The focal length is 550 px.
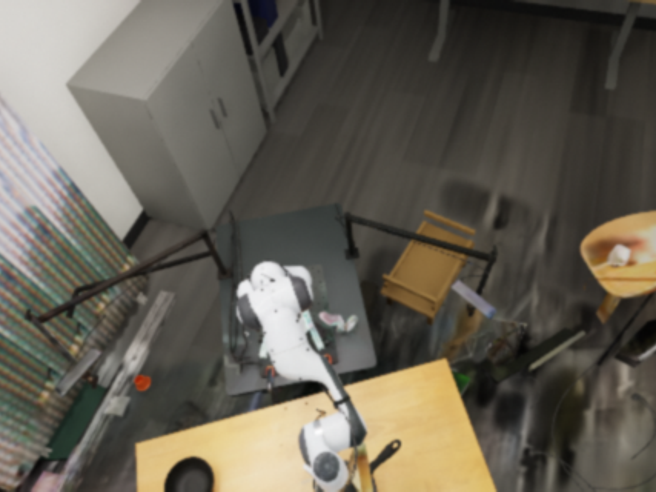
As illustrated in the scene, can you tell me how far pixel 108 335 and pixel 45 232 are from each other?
751mm

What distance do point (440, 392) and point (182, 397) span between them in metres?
1.489

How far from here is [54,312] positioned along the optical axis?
200.7 cm

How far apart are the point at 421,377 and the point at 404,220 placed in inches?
58.19

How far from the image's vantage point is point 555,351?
2.766 m

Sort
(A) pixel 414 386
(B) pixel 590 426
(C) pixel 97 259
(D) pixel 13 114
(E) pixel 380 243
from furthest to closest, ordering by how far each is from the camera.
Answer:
(E) pixel 380 243
(C) pixel 97 259
(B) pixel 590 426
(D) pixel 13 114
(A) pixel 414 386

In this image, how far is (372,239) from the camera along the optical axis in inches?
130.92

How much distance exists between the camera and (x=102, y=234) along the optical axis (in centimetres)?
277.7

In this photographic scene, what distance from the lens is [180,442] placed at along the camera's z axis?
2.024 meters

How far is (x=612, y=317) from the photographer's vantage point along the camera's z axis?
288.0 cm

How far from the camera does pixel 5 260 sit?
229.3 centimetres

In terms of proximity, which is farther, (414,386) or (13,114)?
(13,114)

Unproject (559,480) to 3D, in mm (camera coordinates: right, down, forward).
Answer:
(1070, 1081, 2470)

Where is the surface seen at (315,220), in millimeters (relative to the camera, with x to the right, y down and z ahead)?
(-56, -117, 2522)

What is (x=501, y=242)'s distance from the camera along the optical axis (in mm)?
3217

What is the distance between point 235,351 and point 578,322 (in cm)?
185.2

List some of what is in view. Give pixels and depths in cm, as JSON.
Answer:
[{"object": "hand controller", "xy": [341, 323], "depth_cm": 216.6}]

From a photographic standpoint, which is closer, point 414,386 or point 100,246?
point 414,386
